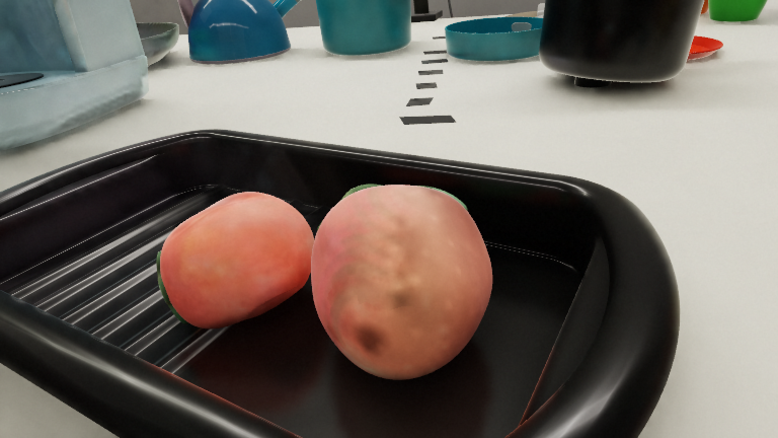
In this photo, of the small teal saucepan and the red toy fruit near (228,268), the one closer to the camera is the red toy fruit.
The true width of the toy fruit near (393,243) is 49 mm.
To grasp the red toy fruit near (228,268), the gripper must open about 50 mm.
